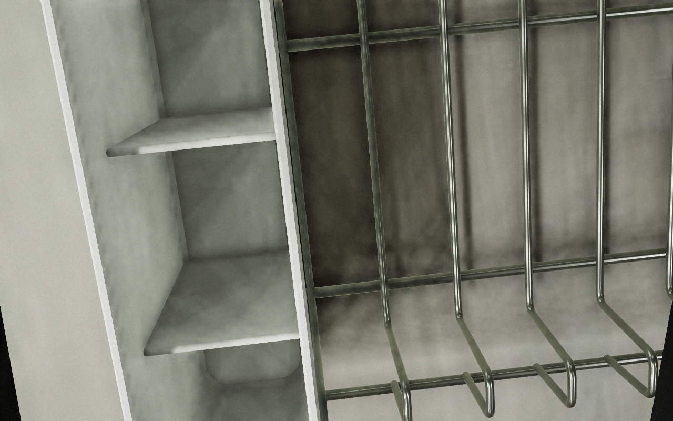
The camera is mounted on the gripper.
Operator: Robot, how far forward along the tool axis is the wire dish rack located at 604,16 from your fingertips?
Robot: Approximately 13.3 centimeters.
Operator: lateral delta fingertips to the wire dish rack located at 604,16
Robot: It comes to 8.6 centimeters to the right.
Operator: From the tips of the fingers, how far forward along the approach axis is pixel 404,187?
Robot: 14.0 centimeters from the fingertips.
Operator: how do i move the hand so it points straight at pixel 577,59, left/right and up/down
Robot: Just 8.4 centimeters to the right and 2.3 centimeters up.
Operator: in gripper frame, up/down to the wire dish rack located at 604,16?
Robot: Roughly 3.9 centimeters up.
Operator: Along the gripper's forward direction, how far do the fingertips have left to pixel 577,59?
Robot: Still 14.8 centimeters.
Operator: To point the jaws dead-on at pixel 90,378, how much should they move horizontally and vertically in the end effector's frame?
Robot: Slide 9.2 centimeters to the left and 9.1 centimeters down.
Operator: how much further forward from the jaw tips to pixel 90,378
Robot: Close to 12.6 centimeters.
